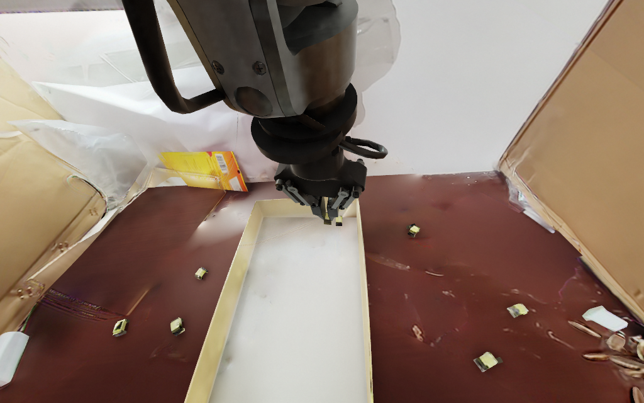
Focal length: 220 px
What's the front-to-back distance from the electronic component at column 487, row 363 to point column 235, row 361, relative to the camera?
My estimate is 3.5 centimeters.
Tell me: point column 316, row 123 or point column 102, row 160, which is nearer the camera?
Point column 316, row 123.
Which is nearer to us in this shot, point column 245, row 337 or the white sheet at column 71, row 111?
I'd say point column 245, row 337.
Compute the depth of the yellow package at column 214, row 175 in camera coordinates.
I'd say 43.2 centimeters.
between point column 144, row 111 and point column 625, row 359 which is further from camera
Point column 144, row 111 is further.
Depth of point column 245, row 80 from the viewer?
I'd say 8.3 centimeters.
